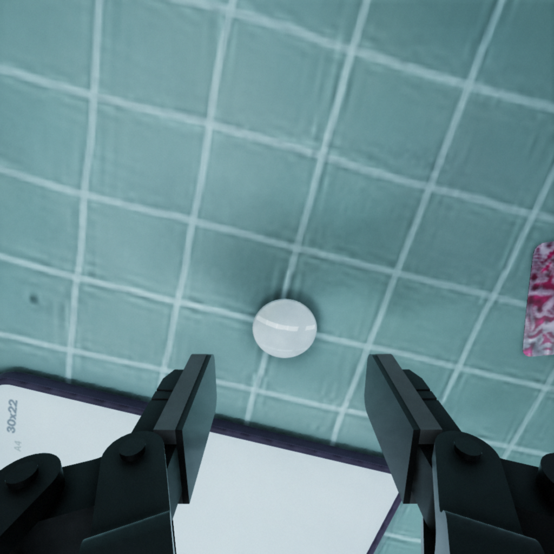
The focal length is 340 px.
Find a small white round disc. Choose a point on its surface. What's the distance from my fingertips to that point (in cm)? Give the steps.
Where the fingertips would meet: pixel (291, 384), depth ≈ 11.1 cm
Small white round disc: pixel (283, 317), depth ≈ 14.9 cm
Ahead = object depth − fingertip depth = 14.9 − 11.1 = 3.8 cm
Right of the fingertips ≈ -0.2 cm
Down from the fingertips ≈ -1.7 cm
Distance = √(ahead² + right² + down²) = √(3.8² + (-0.2)² + (-1.7)²) = 4.2 cm
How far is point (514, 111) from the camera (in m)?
0.134
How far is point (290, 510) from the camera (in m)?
0.188
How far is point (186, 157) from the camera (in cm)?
14.0
